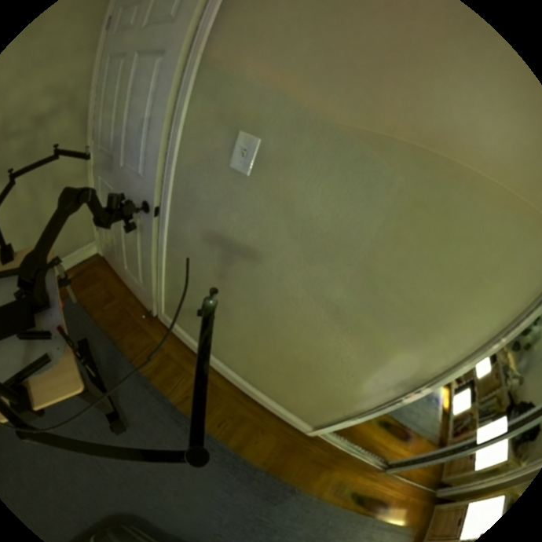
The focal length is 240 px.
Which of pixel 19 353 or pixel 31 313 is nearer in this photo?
pixel 19 353

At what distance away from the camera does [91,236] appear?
155.9 cm

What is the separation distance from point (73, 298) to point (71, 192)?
45.8 centimetres

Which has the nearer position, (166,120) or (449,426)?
(166,120)

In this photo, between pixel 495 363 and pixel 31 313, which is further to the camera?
pixel 495 363

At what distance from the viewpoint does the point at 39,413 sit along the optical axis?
0.305m

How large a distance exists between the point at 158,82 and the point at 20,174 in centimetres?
68.5

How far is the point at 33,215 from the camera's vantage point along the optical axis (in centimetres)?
95.5

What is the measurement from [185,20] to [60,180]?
1.288 metres

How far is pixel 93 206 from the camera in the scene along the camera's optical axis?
2.080 feet

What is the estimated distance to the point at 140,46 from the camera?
0.552 metres

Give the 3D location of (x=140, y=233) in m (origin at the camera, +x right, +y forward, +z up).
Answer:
(-0.706, 1.129, 0.207)

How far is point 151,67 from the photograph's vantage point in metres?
0.585

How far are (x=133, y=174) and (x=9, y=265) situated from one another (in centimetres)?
70.8

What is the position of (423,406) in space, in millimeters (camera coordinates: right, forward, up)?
(732, 819, -629)

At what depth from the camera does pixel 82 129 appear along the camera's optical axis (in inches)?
37.73

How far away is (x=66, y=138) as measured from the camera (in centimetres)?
89.8
